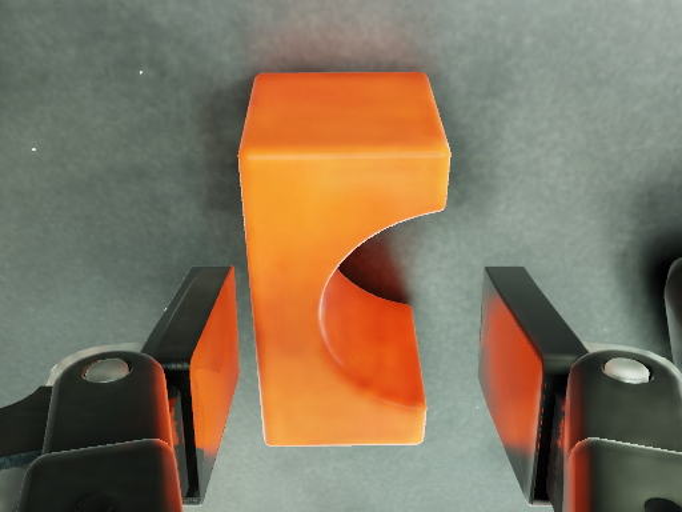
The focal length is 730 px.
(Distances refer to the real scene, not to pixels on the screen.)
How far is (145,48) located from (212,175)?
2.5 cm

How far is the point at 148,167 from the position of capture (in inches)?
5.25

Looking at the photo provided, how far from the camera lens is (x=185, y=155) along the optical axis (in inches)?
5.20

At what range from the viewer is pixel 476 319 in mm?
155

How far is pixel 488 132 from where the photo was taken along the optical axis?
0.428ft

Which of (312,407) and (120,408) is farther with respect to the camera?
(312,407)

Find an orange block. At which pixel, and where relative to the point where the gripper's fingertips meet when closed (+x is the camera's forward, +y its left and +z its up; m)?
(325,128), offset (-0.025, 0.005, 0.028)

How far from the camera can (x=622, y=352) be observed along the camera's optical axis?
3.32 inches

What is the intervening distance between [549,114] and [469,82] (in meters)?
0.016

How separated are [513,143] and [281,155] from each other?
5.2 centimetres

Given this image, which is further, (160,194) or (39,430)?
(160,194)

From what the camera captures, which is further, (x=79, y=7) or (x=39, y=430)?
(x=79, y=7)

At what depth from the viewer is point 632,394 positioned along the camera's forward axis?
0.076 m

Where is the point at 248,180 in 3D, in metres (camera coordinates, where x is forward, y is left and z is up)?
(0.101, 0.013, 0.010)

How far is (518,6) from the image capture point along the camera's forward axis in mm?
118

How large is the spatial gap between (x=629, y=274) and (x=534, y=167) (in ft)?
0.111

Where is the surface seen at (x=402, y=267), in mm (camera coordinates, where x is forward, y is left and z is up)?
(147, -13, -2)

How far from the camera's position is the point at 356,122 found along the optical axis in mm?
106
